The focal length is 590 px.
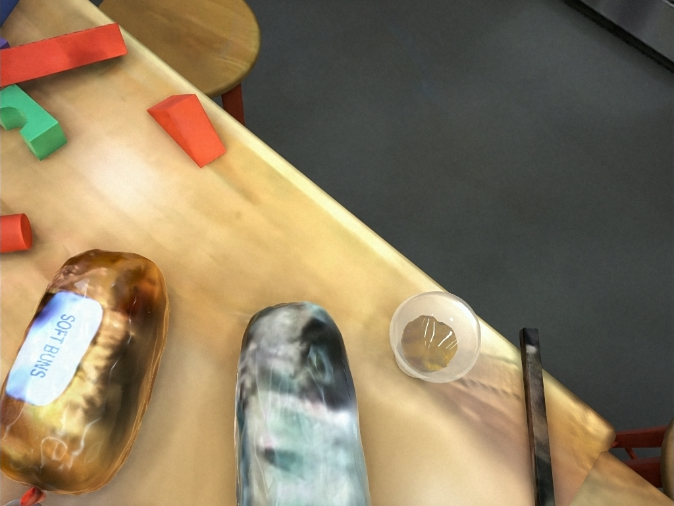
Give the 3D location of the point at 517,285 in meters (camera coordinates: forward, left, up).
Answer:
(1.815, -0.554, -0.100)

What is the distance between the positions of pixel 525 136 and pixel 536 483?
168.8 centimetres

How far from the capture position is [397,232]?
183.9cm

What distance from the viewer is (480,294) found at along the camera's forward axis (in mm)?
1786

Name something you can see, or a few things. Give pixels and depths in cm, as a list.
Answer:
- long red block [68, 57]: 67.5 cm
- long dark bar [538, 434]: 58.9 cm
- red triangle block [204, 138]: 67.7 cm
- small green arch block [14, 109]: 64.4 cm
- wrapped loaf [289, 349]: 50.3 cm

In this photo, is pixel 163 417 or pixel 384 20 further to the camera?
pixel 384 20

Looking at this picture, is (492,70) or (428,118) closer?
(428,118)

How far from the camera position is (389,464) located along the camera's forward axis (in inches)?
22.43

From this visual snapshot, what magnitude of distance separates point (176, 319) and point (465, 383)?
0.998 feet

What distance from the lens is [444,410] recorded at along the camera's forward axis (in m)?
0.600

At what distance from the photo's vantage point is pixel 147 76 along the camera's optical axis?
729 mm

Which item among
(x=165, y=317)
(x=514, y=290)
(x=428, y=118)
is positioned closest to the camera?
(x=165, y=317)

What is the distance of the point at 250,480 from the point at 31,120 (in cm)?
44.9

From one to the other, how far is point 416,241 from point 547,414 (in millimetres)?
1239

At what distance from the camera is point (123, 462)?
20.05 inches

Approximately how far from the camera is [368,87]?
2.071 metres

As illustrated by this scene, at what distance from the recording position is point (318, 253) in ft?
2.154

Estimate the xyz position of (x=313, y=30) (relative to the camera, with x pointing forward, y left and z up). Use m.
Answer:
(2.152, 0.085, 0.808)
